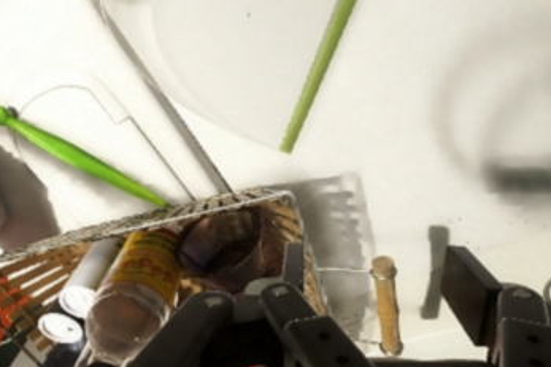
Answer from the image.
Only counting the approach direction, the pepper shaker at pixel (x=64, y=329) is forward of the fingertip plane by 0.195 m.
Measured in the wrist cam image, the pepper shaker at pixel (x=64, y=329)'s vertical distance from the end effector's aim line is 0.169 m down.
Lining my fingers up with the pepper shaker at pixel (x=64, y=329) takes a sideways move of 0.269 m to the left.
